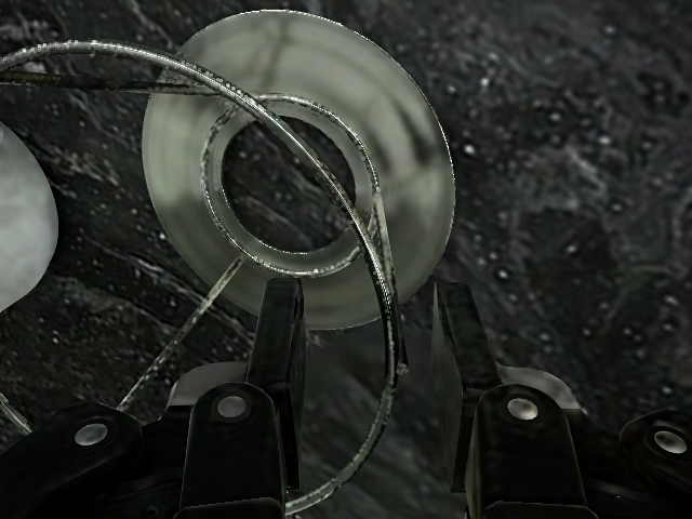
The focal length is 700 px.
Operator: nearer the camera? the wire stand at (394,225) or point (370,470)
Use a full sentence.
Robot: In this photo, of the wire stand at (394,225) and point (370,470), the one closer to the camera is the wire stand at (394,225).
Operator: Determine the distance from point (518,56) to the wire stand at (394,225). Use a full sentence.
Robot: A straight line from point (518,56) to the wire stand at (394,225) would be 5.7 cm long.
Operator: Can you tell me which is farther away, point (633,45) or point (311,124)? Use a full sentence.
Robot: Of point (633,45) and point (311,124), the more remote from the camera is point (311,124).
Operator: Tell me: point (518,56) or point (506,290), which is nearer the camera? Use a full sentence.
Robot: Out of point (518,56) and point (506,290), closest to the camera is point (518,56).
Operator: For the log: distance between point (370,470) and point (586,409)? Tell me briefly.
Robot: The 3D distance between point (370,470) and point (586,409) comes to 8.1 cm.
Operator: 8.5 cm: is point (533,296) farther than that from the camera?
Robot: yes
